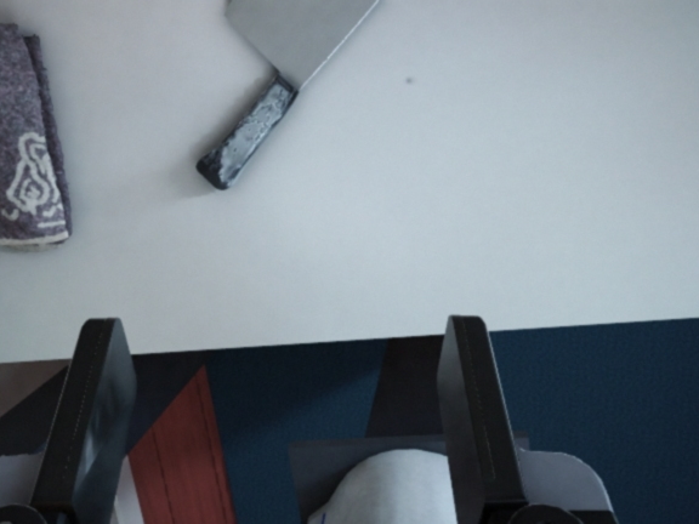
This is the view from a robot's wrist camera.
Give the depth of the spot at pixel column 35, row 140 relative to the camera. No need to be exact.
22 in
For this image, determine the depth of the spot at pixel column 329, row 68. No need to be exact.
22 in
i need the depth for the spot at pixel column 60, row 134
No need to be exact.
23 in
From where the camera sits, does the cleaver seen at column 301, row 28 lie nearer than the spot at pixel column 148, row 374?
yes
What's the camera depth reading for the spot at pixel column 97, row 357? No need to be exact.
5 in
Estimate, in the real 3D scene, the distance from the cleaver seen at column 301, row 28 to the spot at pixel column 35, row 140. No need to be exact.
9 in
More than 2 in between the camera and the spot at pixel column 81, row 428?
yes
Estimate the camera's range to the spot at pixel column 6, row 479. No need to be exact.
4 in
